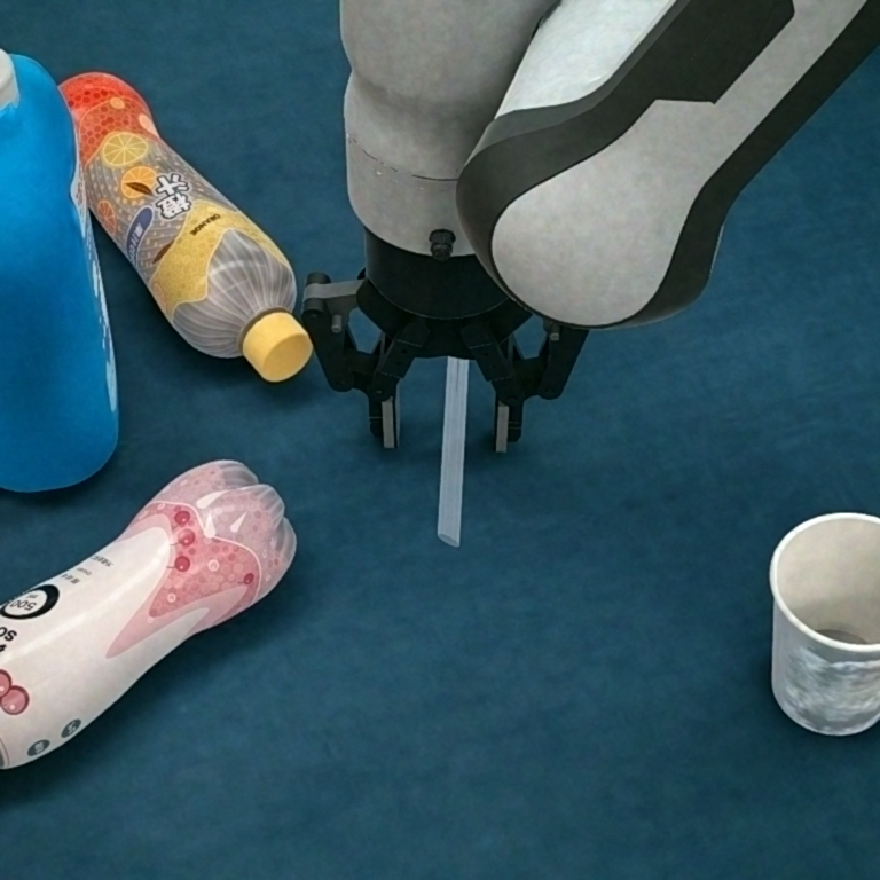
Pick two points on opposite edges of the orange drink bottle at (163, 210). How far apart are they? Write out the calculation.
Physical span ≈ 5.7 cm
Opposite edges: (119, 248), (202, 177)
Span in pixels = √((202 - 119)² + (248 - 177)²) = 109 px
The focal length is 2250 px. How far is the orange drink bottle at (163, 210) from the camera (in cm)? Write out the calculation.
Depth = focal length · physical span / span in pixels = 2250 · 5.7 / 109 = 117.7 cm
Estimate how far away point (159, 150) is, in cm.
118.9
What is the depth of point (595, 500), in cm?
111.0
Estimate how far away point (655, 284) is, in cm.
82.6
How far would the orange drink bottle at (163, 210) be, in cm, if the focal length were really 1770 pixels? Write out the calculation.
Depth = focal length · physical span / span in pixels = 1770 · 5.7 / 109 = 92.6 cm
